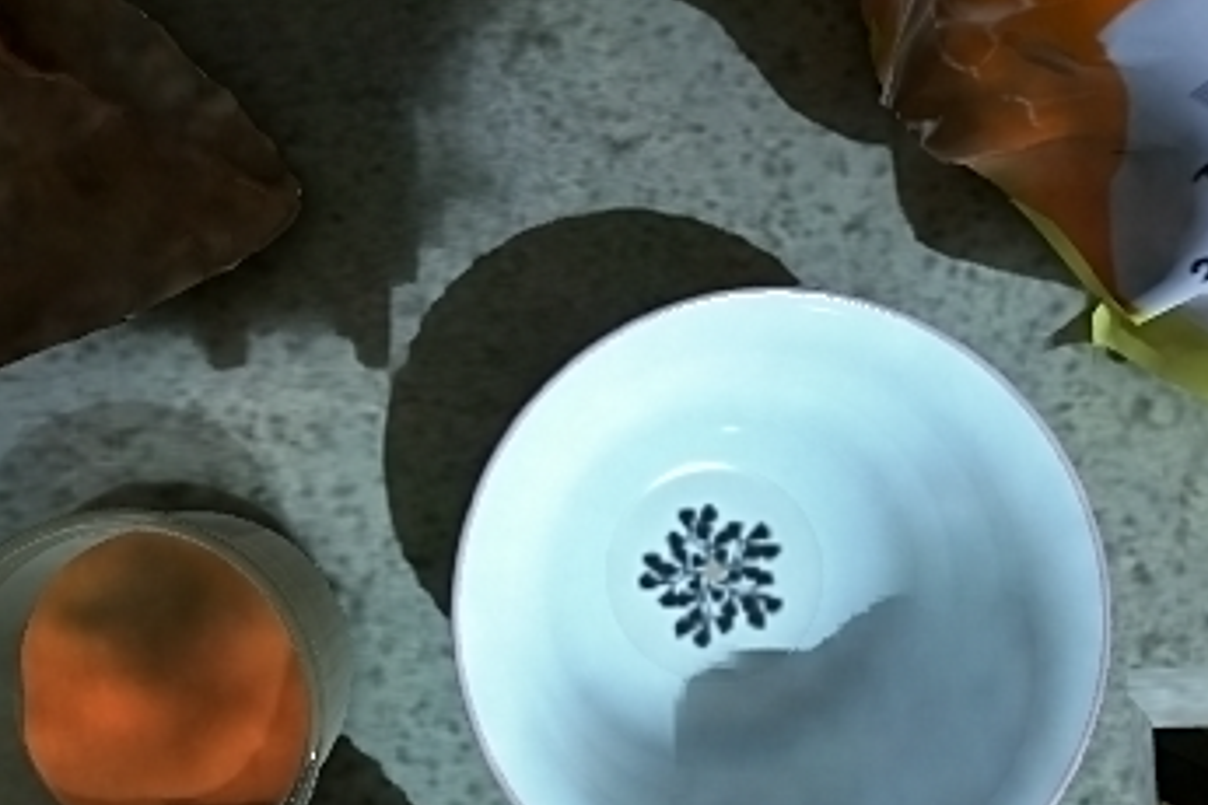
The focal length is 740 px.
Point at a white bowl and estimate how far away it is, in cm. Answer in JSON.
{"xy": [733, 575], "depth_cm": 22.4}
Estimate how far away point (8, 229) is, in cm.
19.1
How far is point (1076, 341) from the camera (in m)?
0.23
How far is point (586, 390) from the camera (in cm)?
17.4
